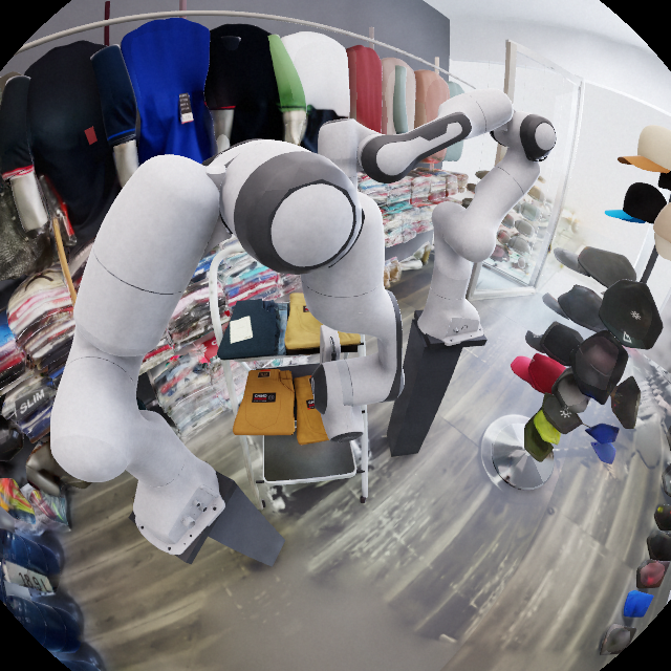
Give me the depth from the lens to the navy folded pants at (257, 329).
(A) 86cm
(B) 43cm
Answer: (A)
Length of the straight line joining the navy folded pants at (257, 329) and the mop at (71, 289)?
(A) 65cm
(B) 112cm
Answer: (A)
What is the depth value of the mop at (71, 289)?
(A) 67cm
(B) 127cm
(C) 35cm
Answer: (A)
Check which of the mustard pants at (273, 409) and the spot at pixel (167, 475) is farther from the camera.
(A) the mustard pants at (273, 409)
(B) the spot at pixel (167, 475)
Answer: (A)
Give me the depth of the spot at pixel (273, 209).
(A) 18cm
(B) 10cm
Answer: (A)
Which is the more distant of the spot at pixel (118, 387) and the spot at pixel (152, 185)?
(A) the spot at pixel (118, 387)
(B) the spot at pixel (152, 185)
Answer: (A)
